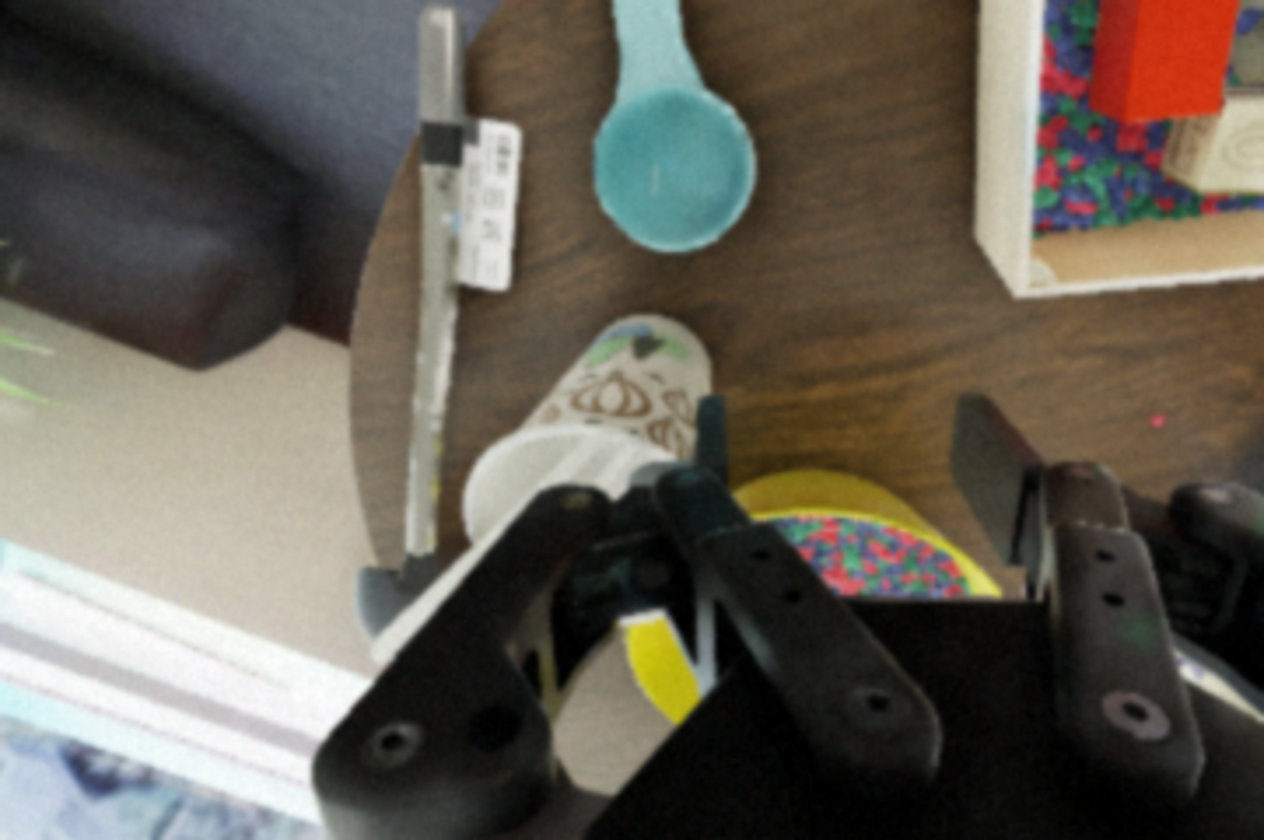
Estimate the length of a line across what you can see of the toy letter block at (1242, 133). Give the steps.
Real span ≈ 3.6 cm
Opposite edges: (1228, 195), (1254, 84)
Apparent span = √((1254 − 1228)² + (195 − 84)²) = 114 px
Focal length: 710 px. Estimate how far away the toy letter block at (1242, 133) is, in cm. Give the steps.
Depth = focal length × real span ÷ apparent span = 710 × 3.6 ÷ 114 = 22.4 cm
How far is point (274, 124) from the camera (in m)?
0.965
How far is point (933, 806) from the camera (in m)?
0.068
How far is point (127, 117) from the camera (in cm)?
97.3
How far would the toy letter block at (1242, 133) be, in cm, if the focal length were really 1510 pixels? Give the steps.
Depth = focal length × real span ÷ apparent span = 1510 × 3.6 ÷ 114 = 47.7 cm
